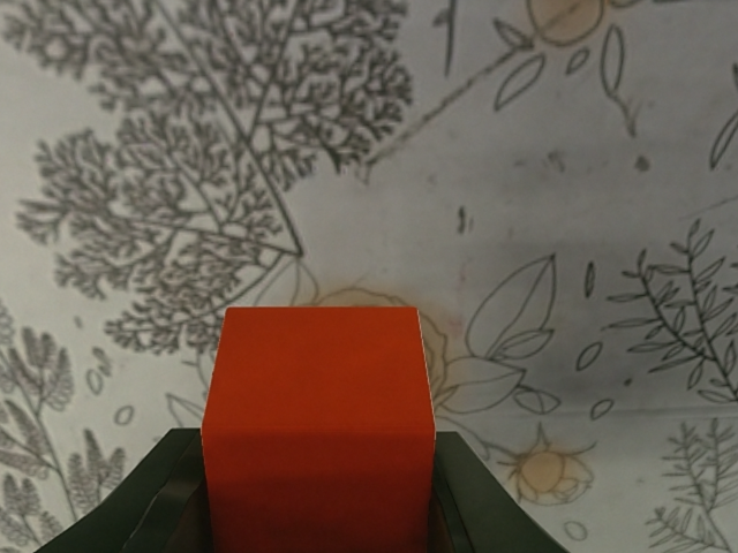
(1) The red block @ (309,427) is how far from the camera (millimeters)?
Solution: 87 mm
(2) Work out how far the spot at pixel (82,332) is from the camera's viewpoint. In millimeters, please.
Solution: 151 mm
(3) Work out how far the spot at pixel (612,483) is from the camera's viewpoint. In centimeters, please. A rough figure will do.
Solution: 19 cm
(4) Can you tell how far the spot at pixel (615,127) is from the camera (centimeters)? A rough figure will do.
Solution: 14 cm
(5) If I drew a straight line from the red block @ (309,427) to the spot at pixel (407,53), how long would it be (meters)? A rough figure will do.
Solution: 0.07 m
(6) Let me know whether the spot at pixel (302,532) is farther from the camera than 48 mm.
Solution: Yes
